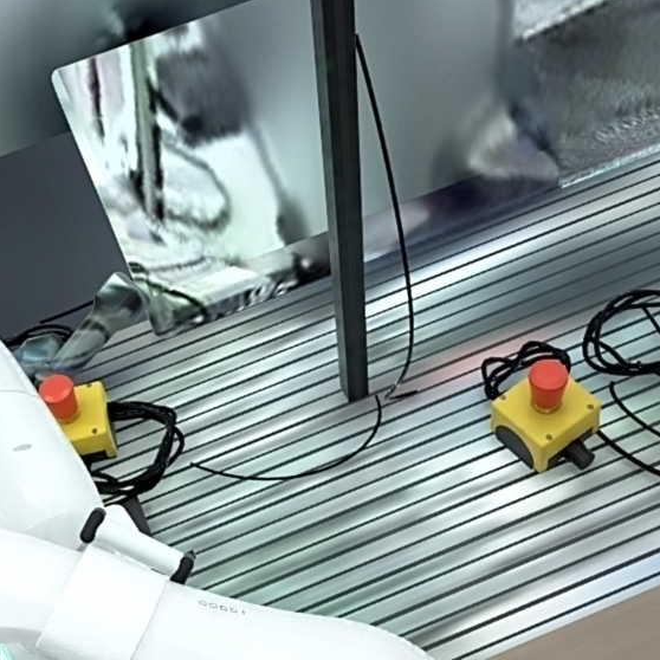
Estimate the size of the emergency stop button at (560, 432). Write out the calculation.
True span ≈ 10.3 cm
Edges: (514, 386), (591, 463)
Span in pixels = √((591 - 514)² + (463 - 386)²) = 109 px
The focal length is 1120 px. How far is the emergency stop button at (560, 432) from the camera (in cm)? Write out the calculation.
Depth = focal length × true span / span in pixels = 1120 × 10.3 / 109 = 105.8 cm
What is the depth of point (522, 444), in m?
1.098
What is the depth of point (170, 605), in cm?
43.0
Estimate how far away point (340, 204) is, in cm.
93.2
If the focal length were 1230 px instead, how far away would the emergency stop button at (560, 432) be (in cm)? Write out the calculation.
Depth = focal length × true span / span in pixels = 1230 × 10.3 / 109 = 116.2 cm
